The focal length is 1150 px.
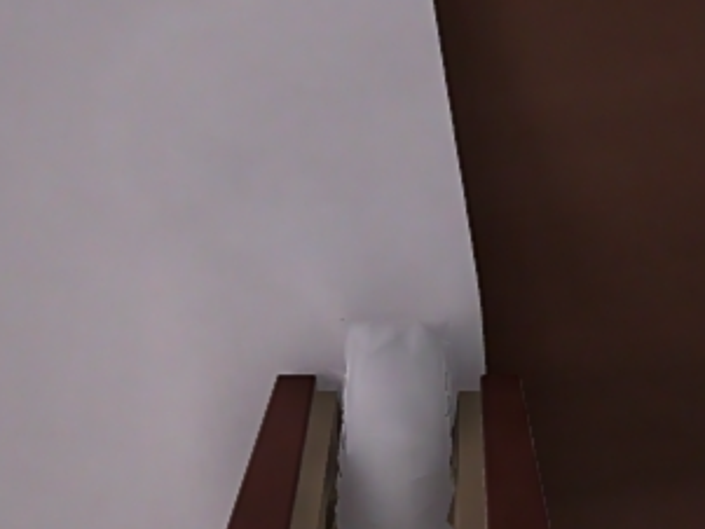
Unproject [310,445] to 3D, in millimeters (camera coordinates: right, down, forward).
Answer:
(-3, 15, 96)

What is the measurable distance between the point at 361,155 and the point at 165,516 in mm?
45

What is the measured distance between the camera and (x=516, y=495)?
88mm

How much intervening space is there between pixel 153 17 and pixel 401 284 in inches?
1.18

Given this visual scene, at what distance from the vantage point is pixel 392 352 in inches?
3.83

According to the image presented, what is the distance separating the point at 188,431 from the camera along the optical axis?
4.42 inches

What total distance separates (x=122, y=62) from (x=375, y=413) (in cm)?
3.5

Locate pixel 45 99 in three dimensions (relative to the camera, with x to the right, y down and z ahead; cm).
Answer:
(-2.6, -1.4, 9.8)

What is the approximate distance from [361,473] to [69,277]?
0.107ft

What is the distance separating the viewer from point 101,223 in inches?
4.05

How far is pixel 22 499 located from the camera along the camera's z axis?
0.12 m

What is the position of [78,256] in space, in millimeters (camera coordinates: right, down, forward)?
(-24, -1, 105)

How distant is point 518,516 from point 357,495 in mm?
15

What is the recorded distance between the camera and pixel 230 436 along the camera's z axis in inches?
4.37

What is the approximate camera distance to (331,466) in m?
0.10

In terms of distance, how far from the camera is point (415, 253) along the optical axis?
0.10 meters

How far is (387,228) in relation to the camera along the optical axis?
0.10 meters
